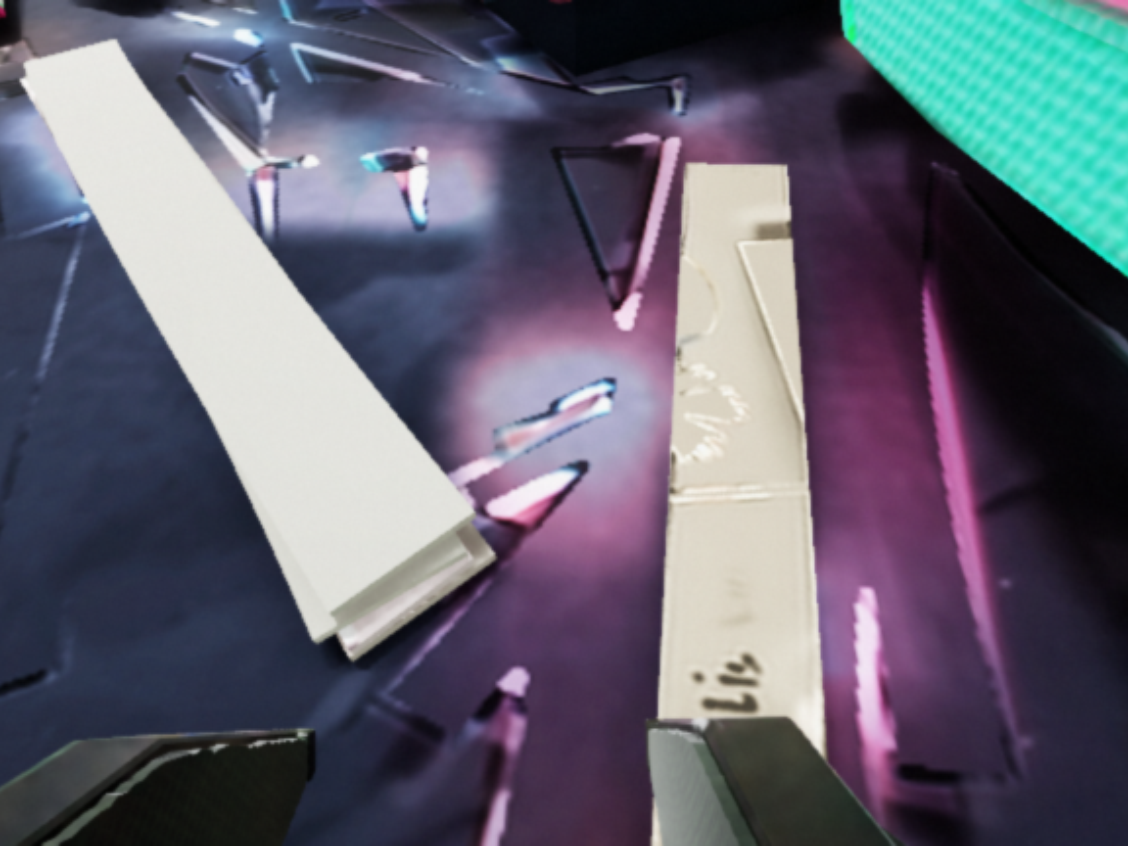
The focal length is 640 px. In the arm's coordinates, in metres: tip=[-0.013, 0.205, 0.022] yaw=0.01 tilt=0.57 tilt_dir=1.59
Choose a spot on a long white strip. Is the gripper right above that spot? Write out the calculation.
Long white strip: pixel (390, 613)
Where the gripper would land: (511, 785)
Error right in the image ≈ -0.023 m
Error up in the image ≈ 0.027 m
Image right, in the arm's axes = (cos(yaw), sin(yaw)) = (cos(0.01), sin(0.01)) = (1.000, 0.010)
Image up, in the arm's axes = (-sin(yaw), cos(yaw)) = (-0.010, 1.000)
Move = error right · image right + error up · image up = -0.023 · (1.000, 0.010) + 0.027 · (-0.010, 1.000) = (-0.023, 0.027) m
Goal = tip + move = (-0.013, 0.205) + (-0.023, 0.027) = (-0.036, 0.232) m
Distance to move = √((-0.023)² + 0.027²) = 0.035 m
Lined up (within 0.02 m)? 0.035 ≥ 0.02, so no
